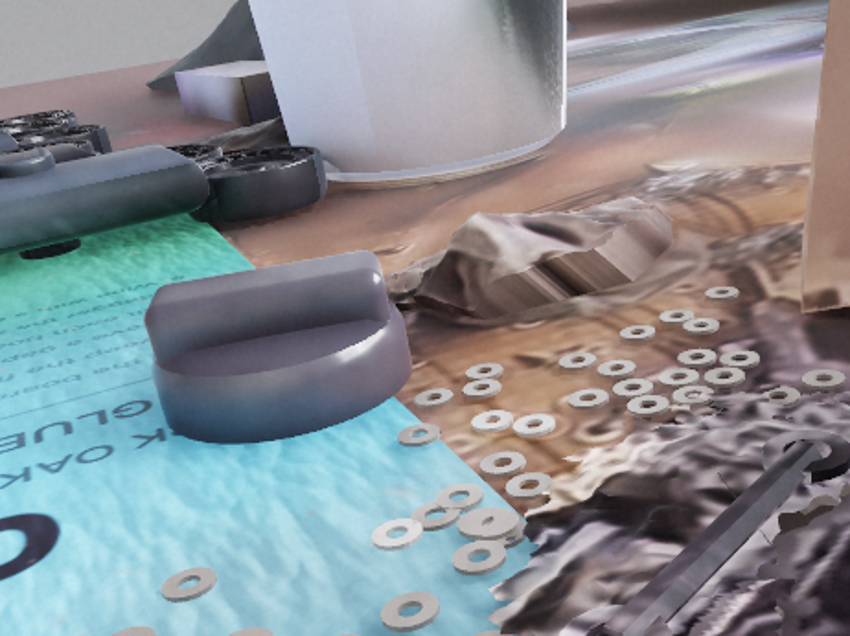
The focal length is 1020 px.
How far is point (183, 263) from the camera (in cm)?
38.9
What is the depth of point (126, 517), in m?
0.206
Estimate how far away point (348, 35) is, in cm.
44.4
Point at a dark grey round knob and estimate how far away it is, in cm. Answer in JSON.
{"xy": [243, 388], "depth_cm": 22.5}
